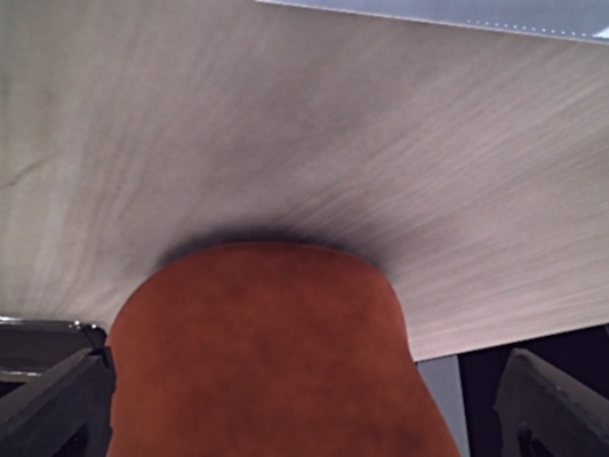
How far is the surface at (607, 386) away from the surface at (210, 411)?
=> I get 1.927 meters.
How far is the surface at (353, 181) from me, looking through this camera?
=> That's 0.125 meters.
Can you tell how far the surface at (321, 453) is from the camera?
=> Roughly 0.105 meters.
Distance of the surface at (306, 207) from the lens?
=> Close to 0.139 meters.
